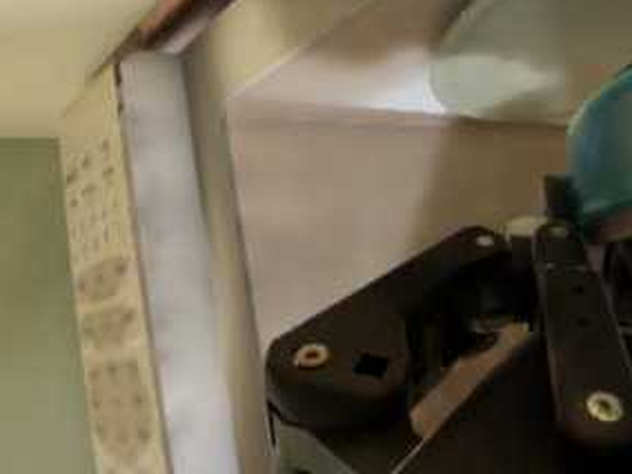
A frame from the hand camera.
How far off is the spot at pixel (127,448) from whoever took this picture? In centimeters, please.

approximately 29.1 centimeters

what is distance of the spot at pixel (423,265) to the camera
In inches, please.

approximately 4.2 inches

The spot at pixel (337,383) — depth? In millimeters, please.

approximately 84 millimeters

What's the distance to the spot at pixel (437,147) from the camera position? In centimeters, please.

approximately 33.0 centimeters

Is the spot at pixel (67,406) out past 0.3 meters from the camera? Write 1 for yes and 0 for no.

1

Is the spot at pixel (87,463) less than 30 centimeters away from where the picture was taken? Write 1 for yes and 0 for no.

0

